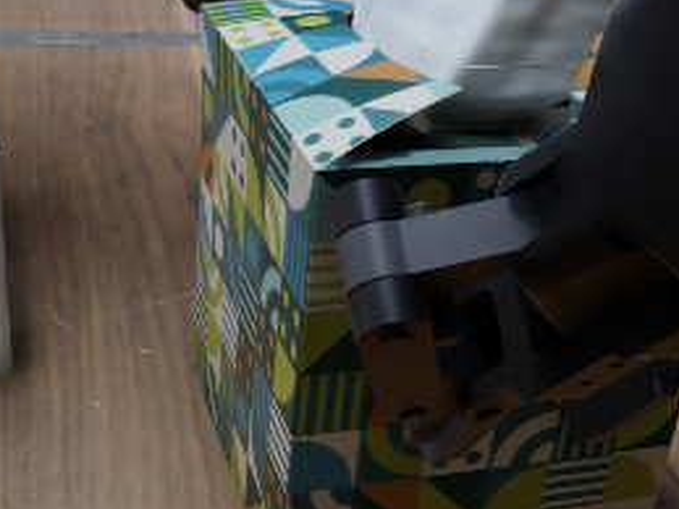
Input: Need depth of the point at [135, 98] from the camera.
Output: 628 millimetres
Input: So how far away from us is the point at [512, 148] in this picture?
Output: 310 millimetres
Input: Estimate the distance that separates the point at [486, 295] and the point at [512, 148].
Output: 64 millimetres
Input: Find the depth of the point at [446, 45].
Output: 319 millimetres
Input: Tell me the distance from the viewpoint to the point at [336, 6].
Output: 379 millimetres
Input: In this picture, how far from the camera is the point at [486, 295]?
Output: 256 millimetres
